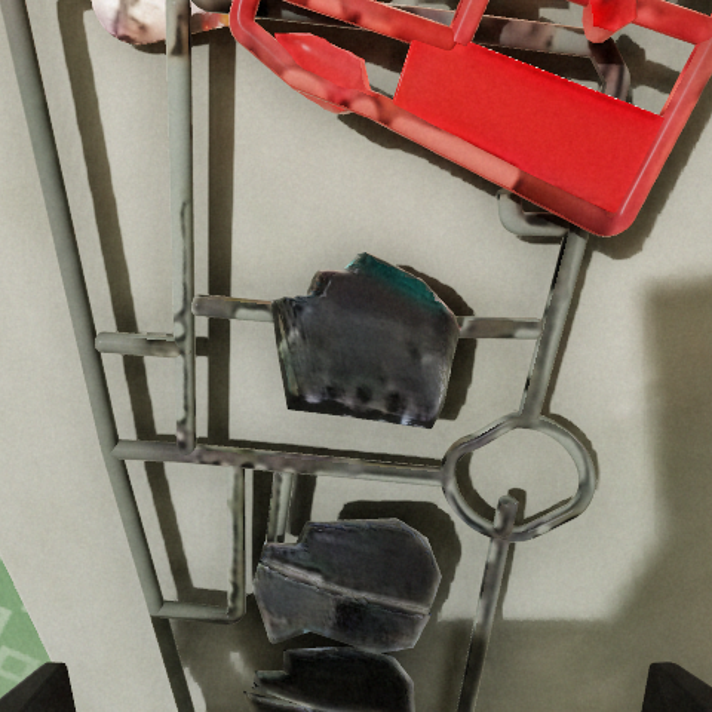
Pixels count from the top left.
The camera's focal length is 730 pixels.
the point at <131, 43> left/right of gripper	Left
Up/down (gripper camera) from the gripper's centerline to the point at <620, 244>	Up
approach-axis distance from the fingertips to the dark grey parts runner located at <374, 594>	0.4 inches
